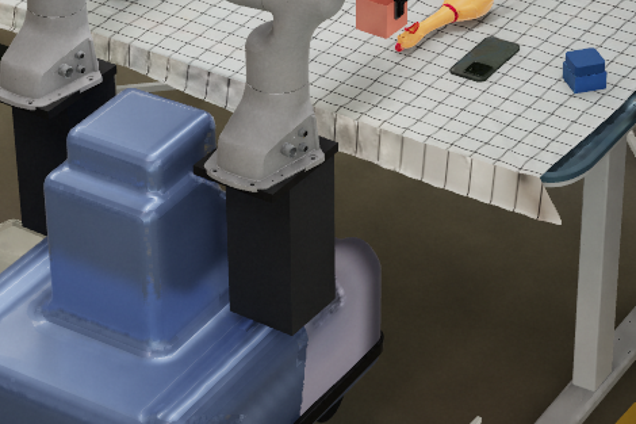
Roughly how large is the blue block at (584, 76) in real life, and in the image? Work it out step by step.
Actual size ~ 8.2 cm
Endpoints: (580, 48), (587, 92)
Size in pixels = sqrt((587 - 580)**2 + (92 - 48)**2) = 45 px
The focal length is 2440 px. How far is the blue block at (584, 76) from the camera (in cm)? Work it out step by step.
Depth = focal length * actual size / size in pixels = 2440 * 8.2 / 45 = 444.6 cm
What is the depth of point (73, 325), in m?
4.488
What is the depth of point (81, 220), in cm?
436.3
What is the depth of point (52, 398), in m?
4.346
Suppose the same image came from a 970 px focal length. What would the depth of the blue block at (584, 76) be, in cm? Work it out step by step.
Depth = focal length * actual size / size in pixels = 970 * 8.2 / 45 = 176.8 cm
